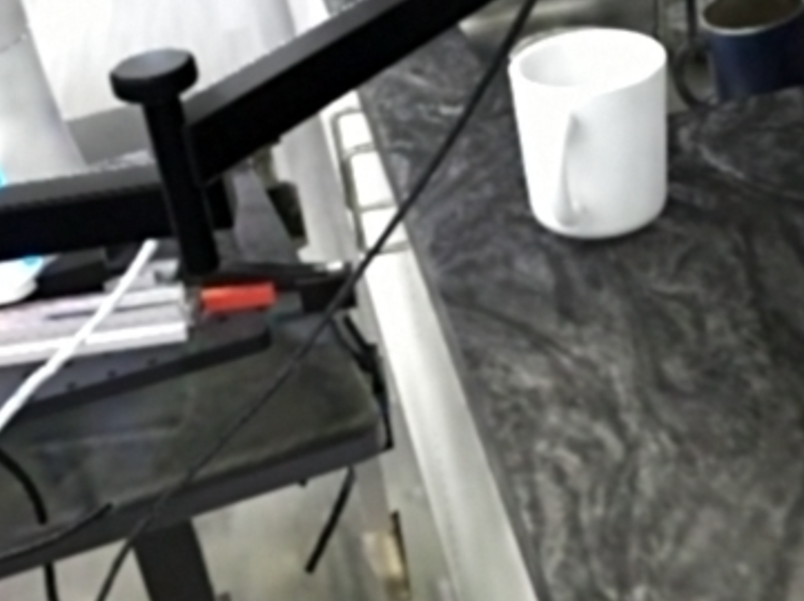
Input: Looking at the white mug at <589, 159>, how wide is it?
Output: 0.075 m
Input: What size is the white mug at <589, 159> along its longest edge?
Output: 0.116 m
